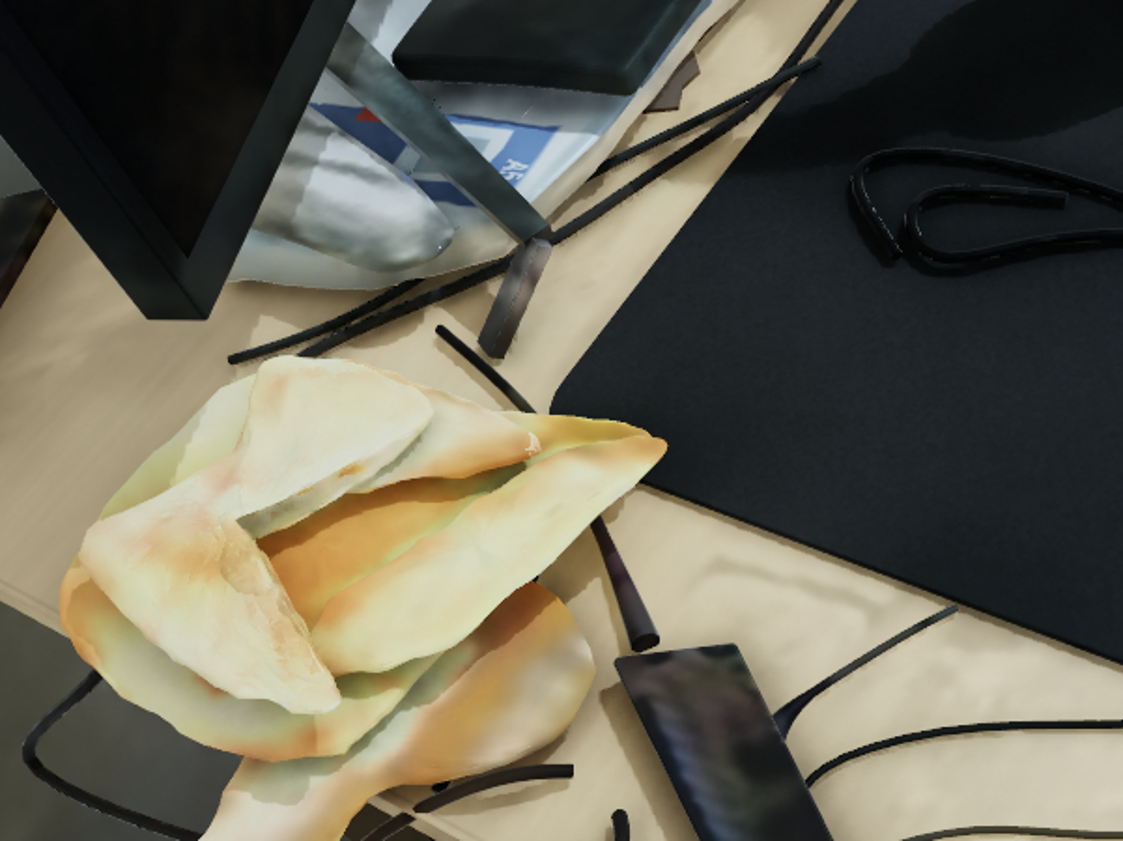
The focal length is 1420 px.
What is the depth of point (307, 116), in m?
0.611
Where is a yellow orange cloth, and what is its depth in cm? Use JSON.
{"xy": [408, 632], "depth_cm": 43.5}
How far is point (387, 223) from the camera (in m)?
0.559
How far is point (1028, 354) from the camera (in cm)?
49.1
